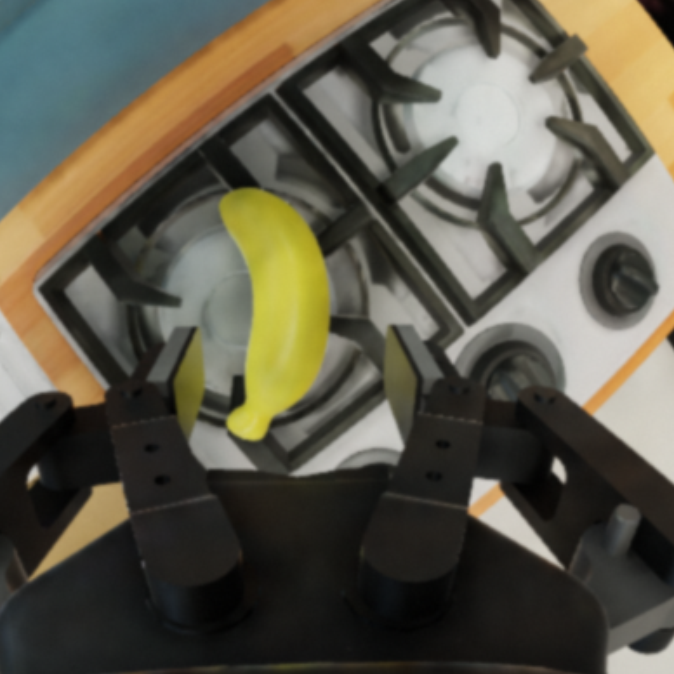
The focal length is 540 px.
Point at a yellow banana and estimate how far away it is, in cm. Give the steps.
Position in the image: (285, 369)
Opposite edges: (272, 194), (279, 411)
Apparent span = √((279 - 272)² + (411 - 194)²) = 217 px
Actual span ≈ 7.9 cm
Distance from the camera = focal length × actual span / apparent span = 540 × 7.9 / 217 = 19.7 cm
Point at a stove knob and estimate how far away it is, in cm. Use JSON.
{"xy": [614, 277], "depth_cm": 22.0}
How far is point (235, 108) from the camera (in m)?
0.232
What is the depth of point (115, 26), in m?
0.137
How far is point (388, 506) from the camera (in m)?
0.066
